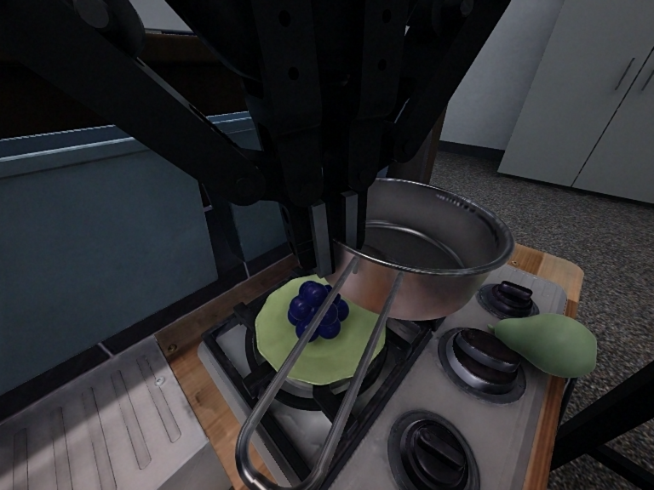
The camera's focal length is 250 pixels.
Query: Depth estimate for the knob near (x=434, y=444), please.
A: 12.9 cm B: 6.5 cm C: 51.0 cm D: 25.7 cm
Result: A
Query: Depth estimate for the surface at (x=516, y=381), please.
A: 8.6 cm B: 17.0 cm C: 33.5 cm
Result: B
Query: Looking at this photo, what's the depth of the green pear near (x=548, y=337)?
A: 16.4 cm B: 9.2 cm
Result: A
Query: What's the range from the camera to the surface at (x=43, y=166)?
A: 4.6 cm B: 22.0 cm C: 10.1 cm
Result: C
Query: how far is the knob near (x=434, y=444) from the green pear near (x=548, y=337) in real life
A: 69.3 cm B: 10.7 cm C: 37.1 cm D: 19.9 cm
Result: B
